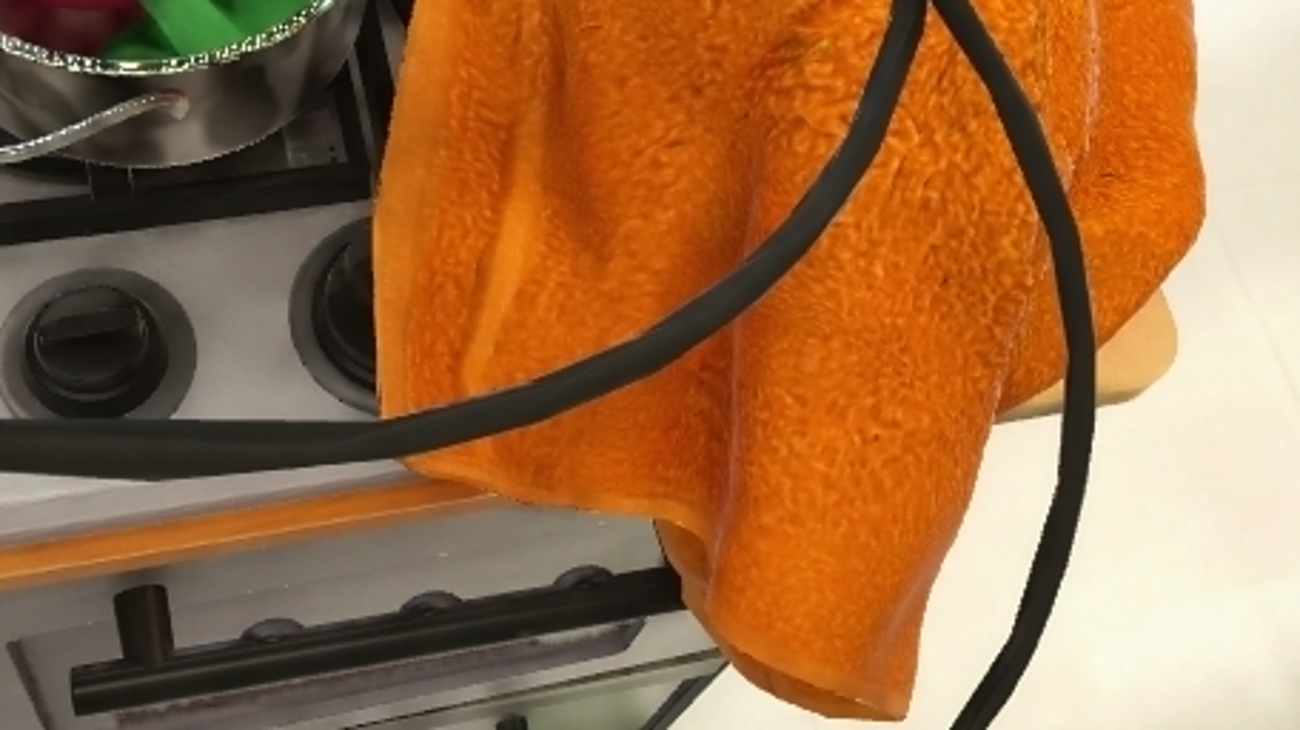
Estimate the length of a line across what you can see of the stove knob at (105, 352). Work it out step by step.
Actual size ≈ 3.6 cm
Edges: (19, 352), (167, 352)
Size in the image = 167 - 19 = 148 px
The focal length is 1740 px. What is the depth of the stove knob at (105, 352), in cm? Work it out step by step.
Distance from the camera = focal length · actual size / size in the image = 1740 · 3.6 / 148 = 42.3 cm
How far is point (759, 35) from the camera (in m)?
0.374
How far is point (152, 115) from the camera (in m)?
0.414
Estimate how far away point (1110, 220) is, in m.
0.415
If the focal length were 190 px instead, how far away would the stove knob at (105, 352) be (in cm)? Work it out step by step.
Distance from the camera = focal length · actual size / size in the image = 190 · 3.6 / 148 = 4.6 cm
